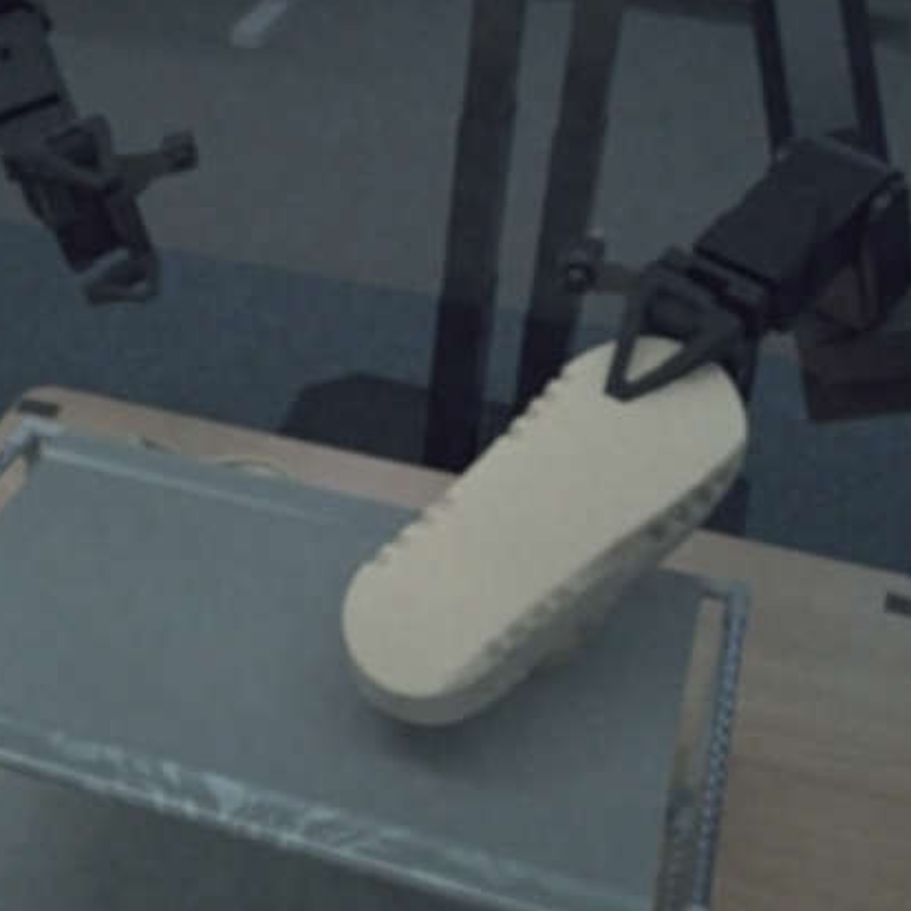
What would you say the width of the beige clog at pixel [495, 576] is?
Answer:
Approx. 10.0cm.
